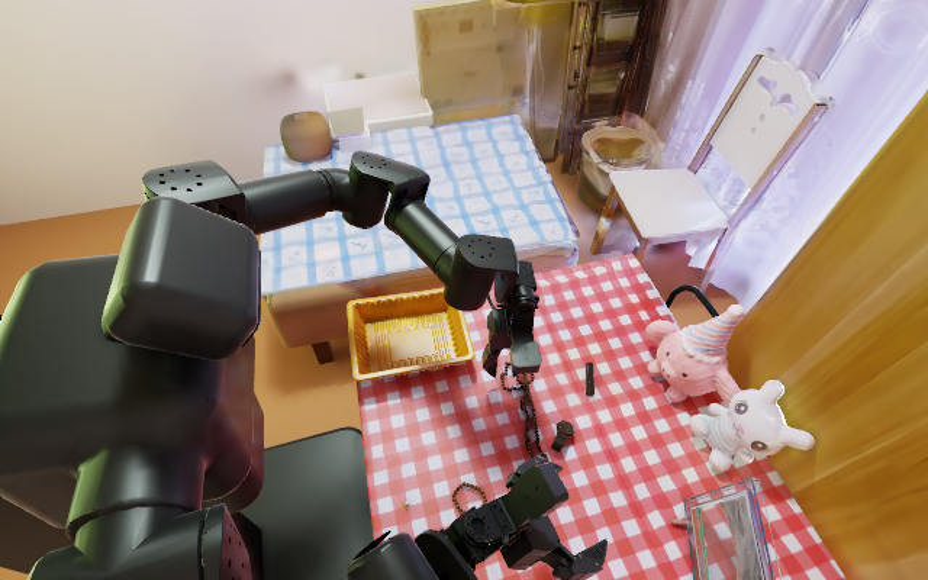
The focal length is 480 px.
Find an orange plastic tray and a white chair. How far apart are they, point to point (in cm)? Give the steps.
Orange plastic tray: at (409, 337), depth ~ 110.6 cm
White chair: at (776, 132), depth ~ 161.9 cm
Offset across the image ~ 135.0 cm
Depth offset = 161.9 - 110.6 = 51.3 cm
Distance = sqrt(offset across the image**2 + depth offset**2) = sqrt(135.0**2 + 51.3**2) = 144.4 cm
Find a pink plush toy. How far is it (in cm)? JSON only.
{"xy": [703, 360], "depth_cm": 93.6}
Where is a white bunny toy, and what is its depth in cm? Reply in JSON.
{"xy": [747, 435], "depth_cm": 85.7}
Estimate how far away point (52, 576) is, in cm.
35.7
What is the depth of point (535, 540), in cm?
58.8
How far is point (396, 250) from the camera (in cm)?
162.1
